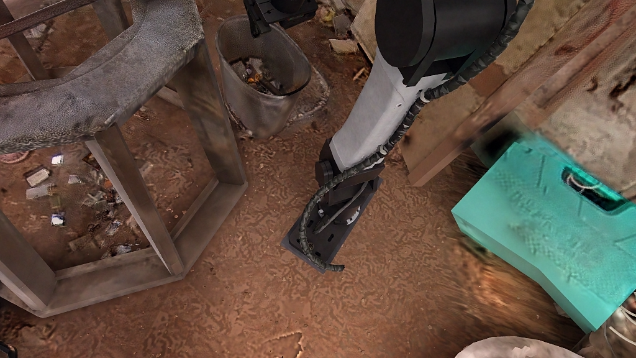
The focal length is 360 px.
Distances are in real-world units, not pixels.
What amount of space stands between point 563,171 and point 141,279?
79.8cm

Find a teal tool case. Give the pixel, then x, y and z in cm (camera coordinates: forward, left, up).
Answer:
(522, 191), at (69.5, -39.6, -2.3)

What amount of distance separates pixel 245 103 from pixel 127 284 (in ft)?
1.260

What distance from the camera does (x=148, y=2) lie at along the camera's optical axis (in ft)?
1.399

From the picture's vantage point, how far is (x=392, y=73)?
0.318m

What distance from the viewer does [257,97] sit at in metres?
0.674

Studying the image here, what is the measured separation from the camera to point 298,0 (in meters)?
0.543

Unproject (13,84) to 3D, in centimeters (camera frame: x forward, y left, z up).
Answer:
(34.1, 28.8, 8.9)

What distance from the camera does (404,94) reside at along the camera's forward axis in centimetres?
32.7

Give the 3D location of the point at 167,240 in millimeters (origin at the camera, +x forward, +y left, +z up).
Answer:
(521, 218, -90)

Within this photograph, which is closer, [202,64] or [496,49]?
[496,49]

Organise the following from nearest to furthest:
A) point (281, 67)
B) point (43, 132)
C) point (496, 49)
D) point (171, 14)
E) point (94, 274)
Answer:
point (496, 49) → point (43, 132) → point (171, 14) → point (94, 274) → point (281, 67)

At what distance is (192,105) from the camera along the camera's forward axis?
0.504 m

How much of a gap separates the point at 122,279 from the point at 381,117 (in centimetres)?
48.9

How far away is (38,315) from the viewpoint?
537 millimetres

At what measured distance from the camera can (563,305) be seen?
67.5 cm

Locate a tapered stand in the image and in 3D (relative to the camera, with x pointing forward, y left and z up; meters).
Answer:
(159, 61), at (0.383, 0.169, 0.125)

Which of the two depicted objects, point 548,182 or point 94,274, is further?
point 548,182

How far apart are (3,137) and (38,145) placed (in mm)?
25
